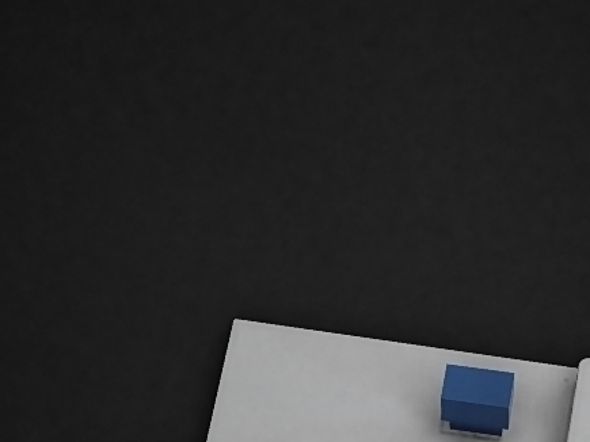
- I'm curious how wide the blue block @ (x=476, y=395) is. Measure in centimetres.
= 2.3
